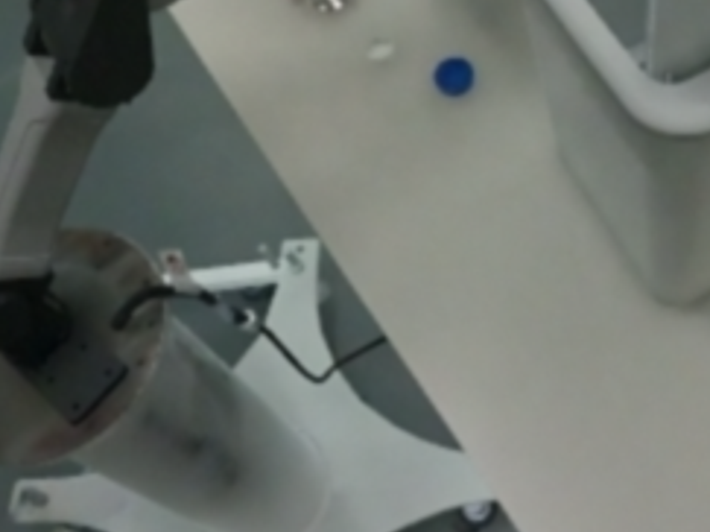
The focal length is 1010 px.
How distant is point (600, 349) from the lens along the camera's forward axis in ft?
2.836

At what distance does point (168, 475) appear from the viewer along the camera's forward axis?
1160mm

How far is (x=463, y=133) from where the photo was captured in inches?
39.01

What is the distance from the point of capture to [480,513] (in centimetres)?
149.0

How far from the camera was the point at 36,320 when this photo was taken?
37.17 inches

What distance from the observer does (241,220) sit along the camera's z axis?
192.2 cm

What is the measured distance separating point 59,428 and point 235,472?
329 millimetres

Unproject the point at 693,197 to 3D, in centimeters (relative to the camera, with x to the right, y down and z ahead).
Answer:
(23.1, -4.7, 66.4)

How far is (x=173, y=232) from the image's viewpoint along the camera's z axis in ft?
6.400

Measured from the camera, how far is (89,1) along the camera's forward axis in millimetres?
681

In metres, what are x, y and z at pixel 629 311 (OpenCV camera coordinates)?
(0.242, 0.038, 0.871)
